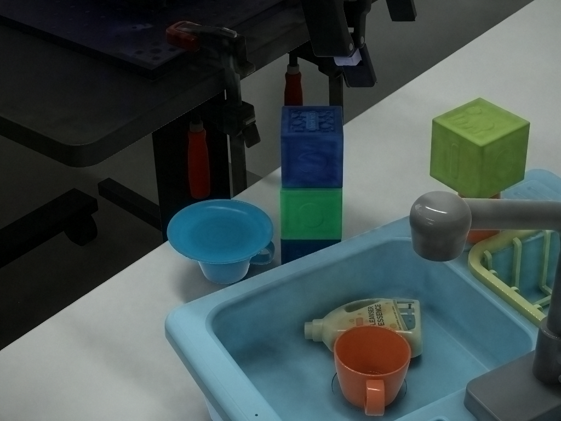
[request] Is the light yellow green drying rack at (x=513, y=292) located more distant from the camera compared to the blue container at (x=228, y=228)?
[reply] No
[request] Depth estimate for the light green block at (x=469, y=134), please. No need to be exact.
[reply] I'd say 0.79 metres.
[request] If you measured from the camera, would the spot at pixel (x=340, y=360) or the spot at pixel (x=475, y=227) be closer?
[reply] The spot at pixel (x=475, y=227) is closest.
[request] How far does the orange container at (x=367, y=361) lie from the point of view of this shot? No need to be exact.
[reply] 0.82 metres, roughly.
[request] Tell me if the spot at pixel (x=462, y=335) is nearer to the camera than 0.4 metres.
[reply] No
[request] I need the actual distance from the light green block at (x=469, y=134) to the light yellow green drying rack at (x=513, y=292), not the on-screen one. No need to be exact.
[reply] About 0.12 metres.
[request] Of the two, the spot at pixel (x=537, y=191) and the spot at pixel (x=37, y=278), which is closest to the camera?
[reply] The spot at pixel (x=537, y=191) is in front.
